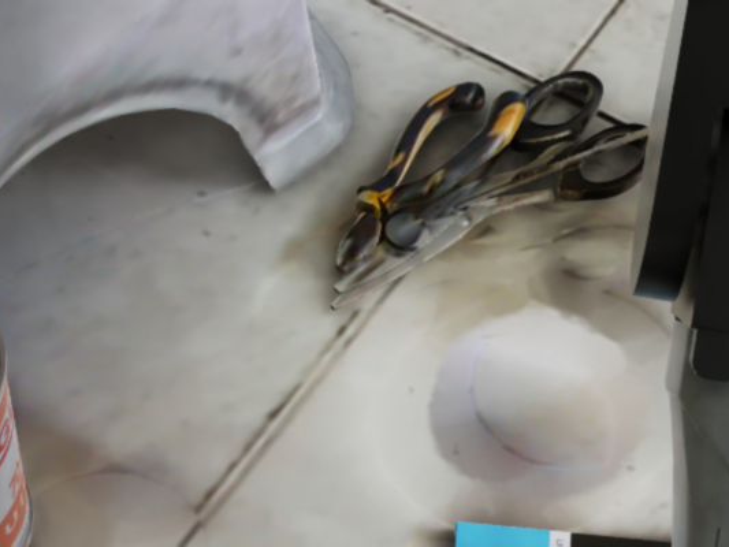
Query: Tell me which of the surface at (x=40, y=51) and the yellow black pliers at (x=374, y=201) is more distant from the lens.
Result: The yellow black pliers at (x=374, y=201).
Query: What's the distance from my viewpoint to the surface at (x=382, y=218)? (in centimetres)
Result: 83.5 cm.
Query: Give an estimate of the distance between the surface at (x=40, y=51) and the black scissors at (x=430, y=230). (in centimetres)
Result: 18.6 cm.
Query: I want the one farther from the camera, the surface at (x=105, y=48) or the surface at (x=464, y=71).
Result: The surface at (x=464, y=71).
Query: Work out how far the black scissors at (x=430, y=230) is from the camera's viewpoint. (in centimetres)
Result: 82.7 cm.
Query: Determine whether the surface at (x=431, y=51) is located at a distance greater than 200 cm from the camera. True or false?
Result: False.
